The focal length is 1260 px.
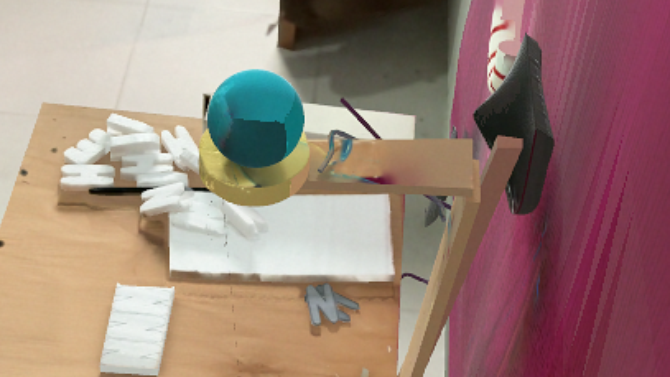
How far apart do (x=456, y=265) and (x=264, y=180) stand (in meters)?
0.21

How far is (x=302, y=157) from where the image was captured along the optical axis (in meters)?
1.12

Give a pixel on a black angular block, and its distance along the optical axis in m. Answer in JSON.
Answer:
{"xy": [514, 97], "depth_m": 1.264}

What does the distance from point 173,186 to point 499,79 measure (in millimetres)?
414

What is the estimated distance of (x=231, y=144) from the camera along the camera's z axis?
1058 millimetres

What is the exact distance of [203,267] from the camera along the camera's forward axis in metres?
1.48

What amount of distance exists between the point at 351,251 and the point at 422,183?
40.2 centimetres

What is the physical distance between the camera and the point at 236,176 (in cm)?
109.3

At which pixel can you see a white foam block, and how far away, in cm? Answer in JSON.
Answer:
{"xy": [130, 325], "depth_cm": 141.0}

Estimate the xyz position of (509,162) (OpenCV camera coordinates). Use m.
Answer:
(0.160, -0.024, 1.163)

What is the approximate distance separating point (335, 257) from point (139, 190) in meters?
0.26

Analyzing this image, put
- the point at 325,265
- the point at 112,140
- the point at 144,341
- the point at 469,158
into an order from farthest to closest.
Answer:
the point at 112,140 → the point at 325,265 → the point at 144,341 → the point at 469,158

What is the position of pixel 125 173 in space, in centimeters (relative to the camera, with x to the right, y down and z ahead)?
(-26.0, -1.8, 157.2)

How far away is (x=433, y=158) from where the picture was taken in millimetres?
1141

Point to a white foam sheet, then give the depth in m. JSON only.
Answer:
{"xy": [344, 252], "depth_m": 1.507}

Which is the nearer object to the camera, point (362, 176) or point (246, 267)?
point (362, 176)

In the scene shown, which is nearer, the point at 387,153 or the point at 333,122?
the point at 387,153

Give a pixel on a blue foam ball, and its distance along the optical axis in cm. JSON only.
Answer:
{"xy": [244, 102], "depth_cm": 104.7}

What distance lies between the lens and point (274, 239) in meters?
1.51

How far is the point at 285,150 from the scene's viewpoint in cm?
107.0

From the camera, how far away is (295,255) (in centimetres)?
149.8
